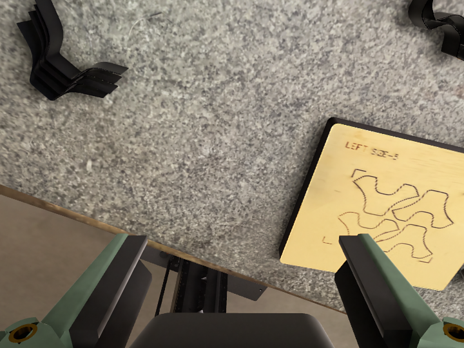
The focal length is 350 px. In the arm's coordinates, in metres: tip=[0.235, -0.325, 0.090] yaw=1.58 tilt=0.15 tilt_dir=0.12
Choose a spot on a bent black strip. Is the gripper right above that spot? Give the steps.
Bent black strip: pixel (449, 48)
Spot straight below the gripper: (241, 107)
Offset right in the image ≈ 0.165 m
Offset up in the image ≈ 0.051 m
Image right, in the arm's axes = (cos(yaw), sin(yaw)) = (cos(1.58), sin(1.58)) = (-0.009, 1.000)
Image up, in the arm's axes = (-sin(yaw), cos(yaw)) = (-1.000, -0.009)
Move = offset right × image right + offset up × image up = 0.165 × (-0.009, 1.000) + 0.051 × (-1.000, -0.009) = (-0.052, 0.165) m
Goal = tip + move = (0.235, -0.325) + (-0.052, 0.165) = (0.183, -0.160) m
Distance to move = √((-0.052)² + 0.165²) = 0.173 m
Lined up (within 0.02 m)? 0.173 ≥ 0.02, so no
